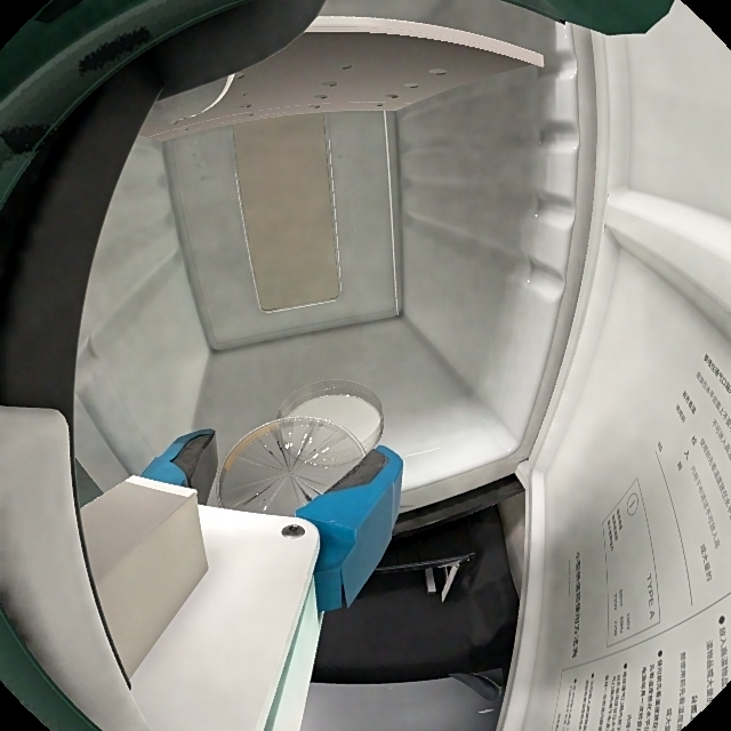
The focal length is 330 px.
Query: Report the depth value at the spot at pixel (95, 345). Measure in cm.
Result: ~14.6 cm.
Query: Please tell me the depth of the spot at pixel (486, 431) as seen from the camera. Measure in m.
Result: ~0.267 m.
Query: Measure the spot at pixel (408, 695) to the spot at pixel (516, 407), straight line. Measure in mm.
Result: ~238 mm.
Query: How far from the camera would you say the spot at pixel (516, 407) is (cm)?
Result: ~23.6 cm.
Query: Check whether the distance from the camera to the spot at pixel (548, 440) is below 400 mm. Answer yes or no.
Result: Yes.
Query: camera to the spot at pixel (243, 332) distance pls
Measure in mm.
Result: ~407 mm.
